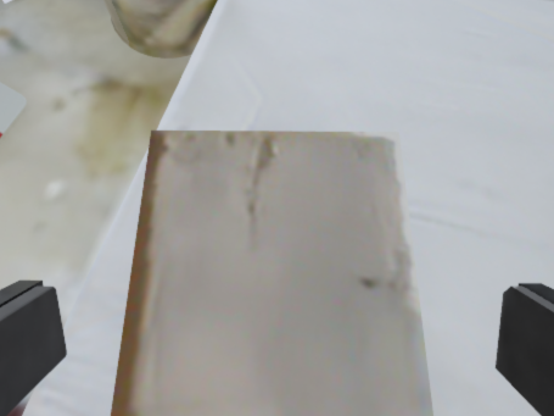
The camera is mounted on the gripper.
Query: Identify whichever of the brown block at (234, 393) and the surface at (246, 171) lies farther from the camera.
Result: The surface at (246, 171), by depth.
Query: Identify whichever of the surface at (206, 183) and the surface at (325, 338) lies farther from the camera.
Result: The surface at (206, 183), by depth.
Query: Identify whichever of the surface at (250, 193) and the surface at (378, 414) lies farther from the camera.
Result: The surface at (250, 193), by depth.
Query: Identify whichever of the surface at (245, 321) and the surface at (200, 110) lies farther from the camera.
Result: The surface at (200, 110), by depth.
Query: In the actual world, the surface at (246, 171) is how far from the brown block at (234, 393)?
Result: They're about 5.7 centimetres apart.
